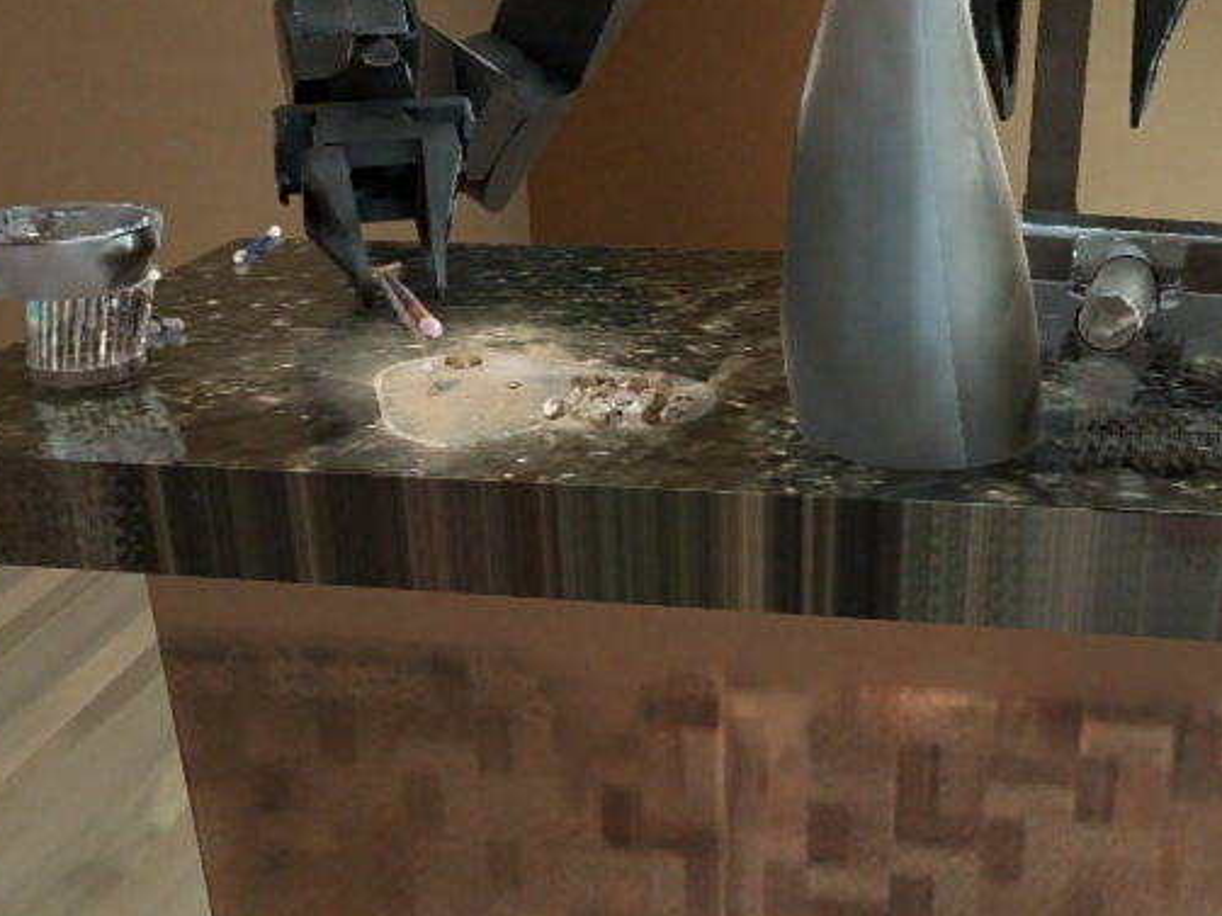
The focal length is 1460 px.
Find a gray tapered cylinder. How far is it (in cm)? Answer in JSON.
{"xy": [883, 219], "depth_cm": 51.6}
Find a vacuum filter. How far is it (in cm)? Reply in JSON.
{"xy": [32, 236], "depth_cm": 60.9}
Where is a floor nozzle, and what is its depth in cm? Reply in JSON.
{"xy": [1174, 266], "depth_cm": 67.2}
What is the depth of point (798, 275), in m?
0.53
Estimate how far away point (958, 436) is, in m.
0.52
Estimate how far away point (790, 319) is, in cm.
53.7
